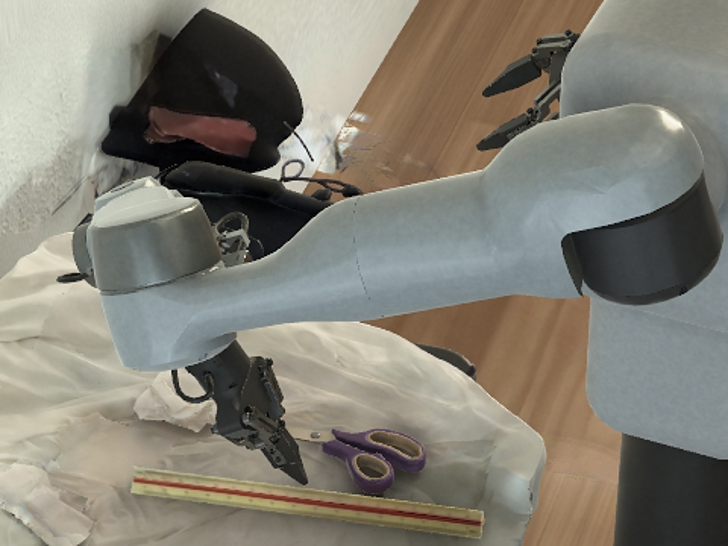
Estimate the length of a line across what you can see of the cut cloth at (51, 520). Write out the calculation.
Actual size ≈ 6.3 cm
Opposite edges: (26, 503), (83, 541)
Size in pixels = √((83 − 26)² + (541 − 503)²) = 69 px
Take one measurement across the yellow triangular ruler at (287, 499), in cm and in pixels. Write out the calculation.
Actual size ≈ 32.3 cm
Opposite edges: (133, 480), (482, 525)
Size in pixels = √((482 − 133)² + (525 − 480)²) = 352 px
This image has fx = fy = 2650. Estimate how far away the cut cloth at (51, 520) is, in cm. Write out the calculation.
Depth = focal length × actual size / size in pixels = 2650 × 6.3 / 69 = 242.0 cm
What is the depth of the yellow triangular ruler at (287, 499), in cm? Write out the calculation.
Depth = focal length × actual size / size in pixels = 2650 × 32.3 / 352 = 243.2 cm
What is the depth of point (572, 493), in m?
3.50
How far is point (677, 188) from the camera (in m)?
1.75
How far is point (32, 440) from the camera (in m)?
2.46
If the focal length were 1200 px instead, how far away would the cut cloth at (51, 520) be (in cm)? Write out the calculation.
Depth = focal length × actual size / size in pixels = 1200 × 6.3 / 69 = 109.6 cm
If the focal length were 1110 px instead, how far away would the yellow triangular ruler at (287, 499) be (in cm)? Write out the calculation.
Depth = focal length × actual size / size in pixels = 1110 × 32.3 / 352 = 101.9 cm
